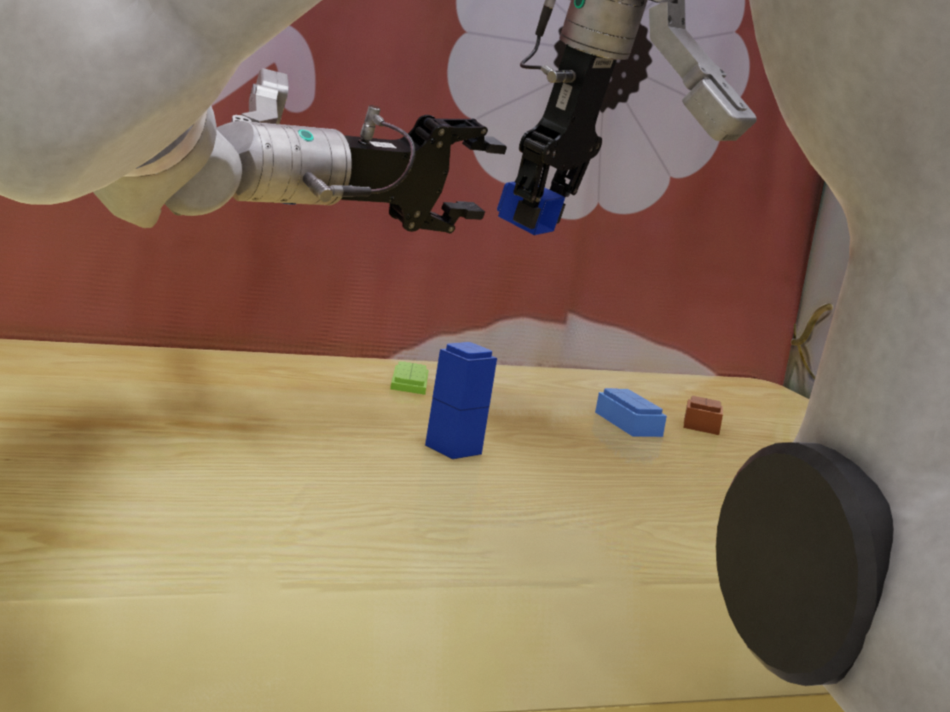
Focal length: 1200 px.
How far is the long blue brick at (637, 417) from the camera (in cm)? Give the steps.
True span ~ 7.0 cm
Edge pixels: (598, 394), (663, 432)
Apparent span = sqrt((663 - 598)**2 + (432 - 394)**2) = 75 px
Depth = focal length * true span / apparent span = 1200 * 7.0 / 75 = 112.0 cm
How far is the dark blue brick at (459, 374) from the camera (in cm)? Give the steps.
True span ~ 4.4 cm
Edge pixels: (436, 371), (493, 380)
Apparent span = sqrt((493 - 436)**2 + (380 - 371)**2) = 58 px
Depth = focal length * true span / apparent span = 1200 * 4.4 / 58 = 91.0 cm
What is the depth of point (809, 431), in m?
0.55
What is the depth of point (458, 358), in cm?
89.0
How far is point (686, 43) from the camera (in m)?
0.89
